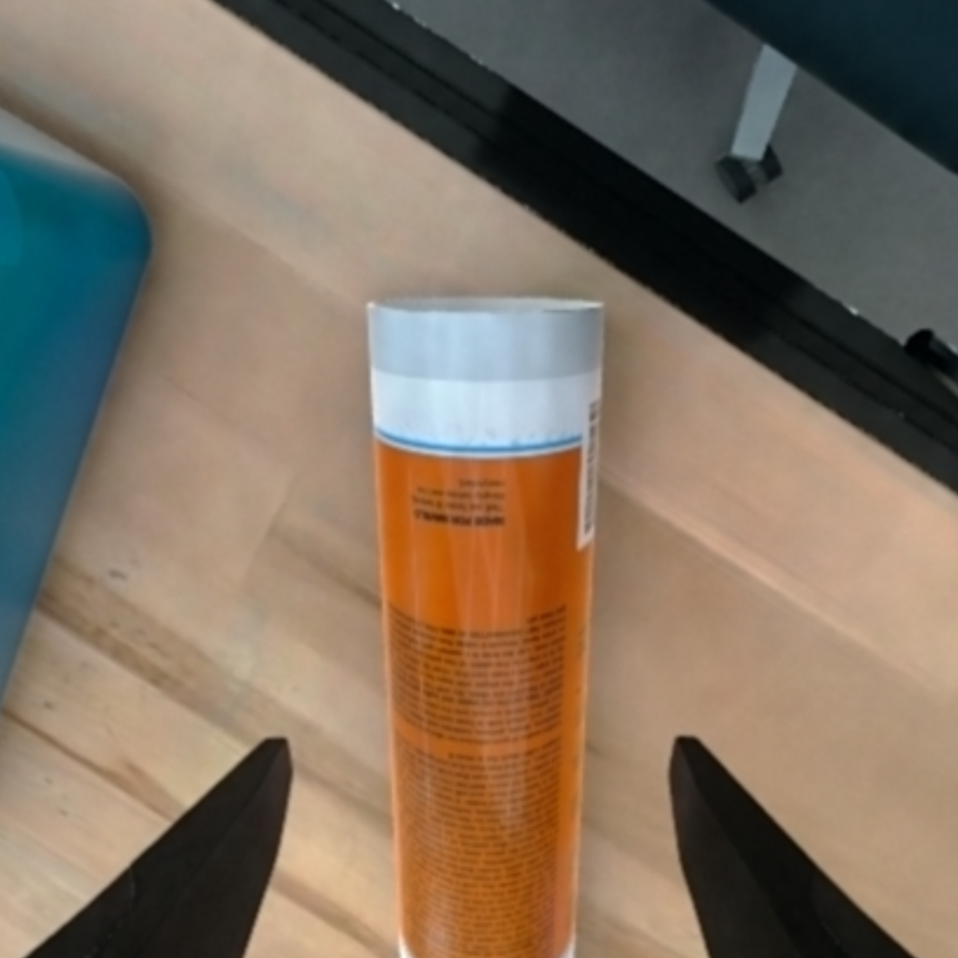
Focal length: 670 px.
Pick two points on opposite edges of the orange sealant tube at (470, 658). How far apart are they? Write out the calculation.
Physical size ≈ 4.5 cm
Edge pixels: (385, 658), (587, 658)
Size in the image = 587 - 385 = 202 px
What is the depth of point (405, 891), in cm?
16.5
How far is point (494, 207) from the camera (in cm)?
15.5
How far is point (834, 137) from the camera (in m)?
0.857
